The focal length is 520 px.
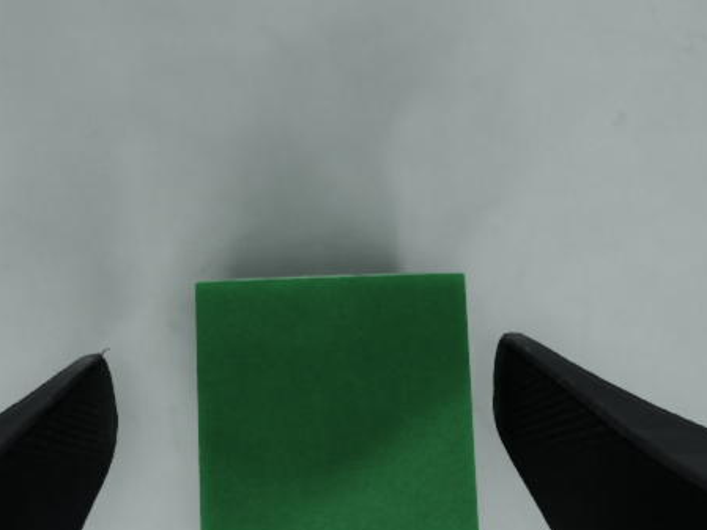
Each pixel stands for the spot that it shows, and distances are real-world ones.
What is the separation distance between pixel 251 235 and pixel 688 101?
134 mm

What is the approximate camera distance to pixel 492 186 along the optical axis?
0.153 m

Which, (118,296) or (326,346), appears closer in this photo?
(326,346)

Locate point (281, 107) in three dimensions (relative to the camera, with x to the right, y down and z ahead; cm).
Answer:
(-2.1, -4.5, 14.5)

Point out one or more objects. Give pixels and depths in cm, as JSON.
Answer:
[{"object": "green cube", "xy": [292, 469], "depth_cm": 9.5}]

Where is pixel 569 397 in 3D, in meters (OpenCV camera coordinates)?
(0.036, 0.022, 0.093)

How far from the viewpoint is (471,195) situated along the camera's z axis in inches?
5.99

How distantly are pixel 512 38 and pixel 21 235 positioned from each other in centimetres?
15.1

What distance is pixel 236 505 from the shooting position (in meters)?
0.093

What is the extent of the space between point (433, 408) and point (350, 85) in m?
0.093

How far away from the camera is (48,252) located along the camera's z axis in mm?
136

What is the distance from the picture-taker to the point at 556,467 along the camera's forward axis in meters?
0.100

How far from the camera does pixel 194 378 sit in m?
0.141

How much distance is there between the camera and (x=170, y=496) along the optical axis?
13.9cm

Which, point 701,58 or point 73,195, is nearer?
point 73,195

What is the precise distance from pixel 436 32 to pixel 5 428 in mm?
143

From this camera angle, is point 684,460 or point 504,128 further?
point 504,128

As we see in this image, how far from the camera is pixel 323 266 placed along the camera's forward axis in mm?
146
